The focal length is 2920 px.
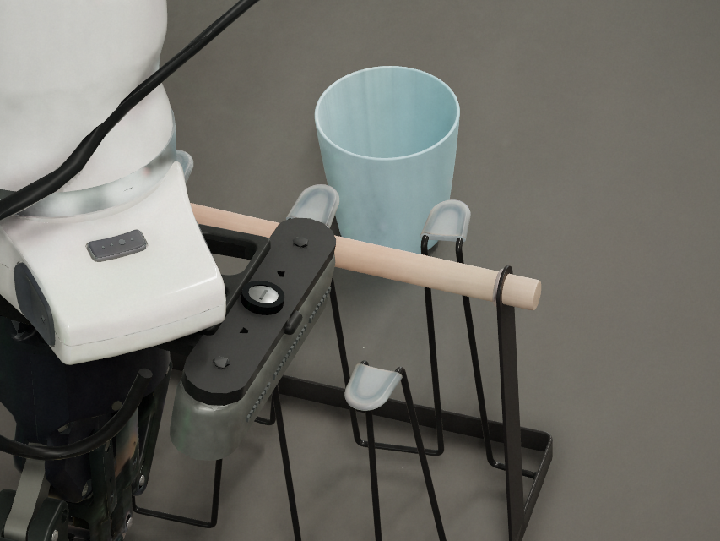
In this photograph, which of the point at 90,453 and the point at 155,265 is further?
the point at 90,453

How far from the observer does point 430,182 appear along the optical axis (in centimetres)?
151.1

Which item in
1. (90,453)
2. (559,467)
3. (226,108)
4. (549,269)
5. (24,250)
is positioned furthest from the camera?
(226,108)

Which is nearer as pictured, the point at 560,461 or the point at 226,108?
the point at 560,461

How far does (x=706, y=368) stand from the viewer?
1488 millimetres

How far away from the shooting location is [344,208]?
1.53 meters

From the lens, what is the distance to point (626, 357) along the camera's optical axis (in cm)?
149.6

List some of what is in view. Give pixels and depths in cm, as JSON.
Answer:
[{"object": "black cup holder", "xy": [524, 291], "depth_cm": 127.7}]

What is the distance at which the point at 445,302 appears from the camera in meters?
1.53

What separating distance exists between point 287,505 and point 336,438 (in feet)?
0.16

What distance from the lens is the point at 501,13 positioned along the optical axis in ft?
5.60

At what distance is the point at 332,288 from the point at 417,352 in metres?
0.15

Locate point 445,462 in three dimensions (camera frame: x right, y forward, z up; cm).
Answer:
(4.2, 144.9, -9.5)

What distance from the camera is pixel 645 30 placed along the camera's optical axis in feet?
5.54

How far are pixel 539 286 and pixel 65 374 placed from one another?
26.5cm

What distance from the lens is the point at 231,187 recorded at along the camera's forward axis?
1.60 metres

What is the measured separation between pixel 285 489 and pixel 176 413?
387mm

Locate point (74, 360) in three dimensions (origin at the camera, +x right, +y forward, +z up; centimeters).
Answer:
(-10.1, 103.2, -3.2)
